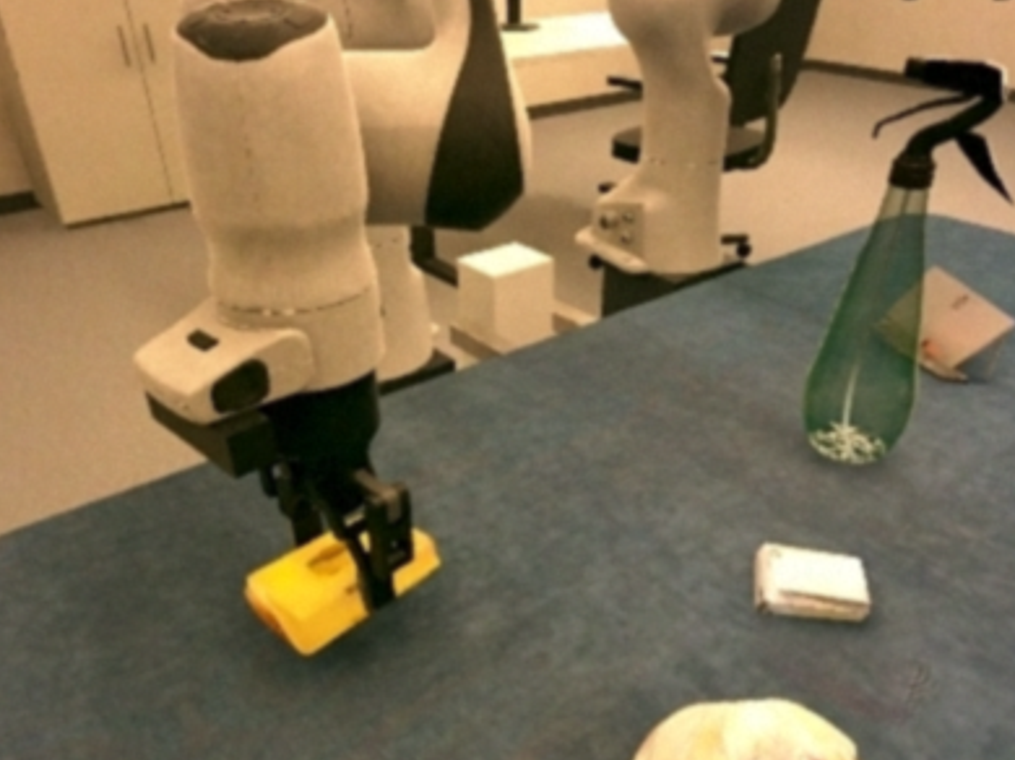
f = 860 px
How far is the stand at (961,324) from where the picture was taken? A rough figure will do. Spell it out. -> thirty-seven inches
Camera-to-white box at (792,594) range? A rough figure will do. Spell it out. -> twenty-four inches
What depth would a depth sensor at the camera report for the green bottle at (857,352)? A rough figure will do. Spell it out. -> twenty-eight inches
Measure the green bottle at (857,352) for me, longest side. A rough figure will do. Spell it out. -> nine inches
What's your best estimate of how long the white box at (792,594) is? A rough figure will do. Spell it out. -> three inches
